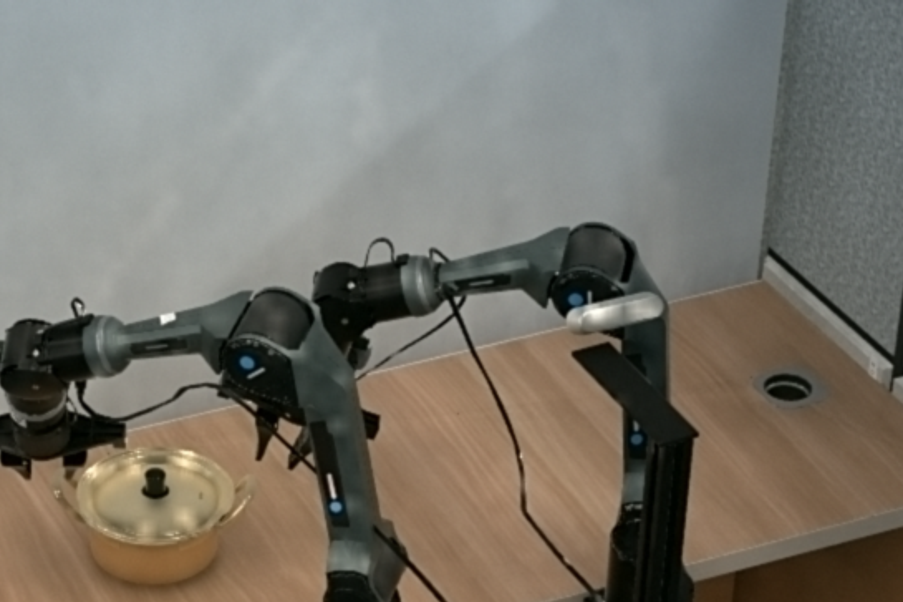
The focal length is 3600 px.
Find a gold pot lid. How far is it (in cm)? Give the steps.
Location: (159, 476)
Edges: (76, 494), (235, 494)
Size in the image = 235 - 76 = 159 px
Real size ≈ 16.4 cm
Depth = focal length × real size / size in the image = 3600 × 16.4 / 159 = 371.3 cm
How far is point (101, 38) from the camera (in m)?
3.639
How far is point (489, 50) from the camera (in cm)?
384.0
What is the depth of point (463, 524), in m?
3.810
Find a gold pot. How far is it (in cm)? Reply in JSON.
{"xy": [118, 558], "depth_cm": 371.0}
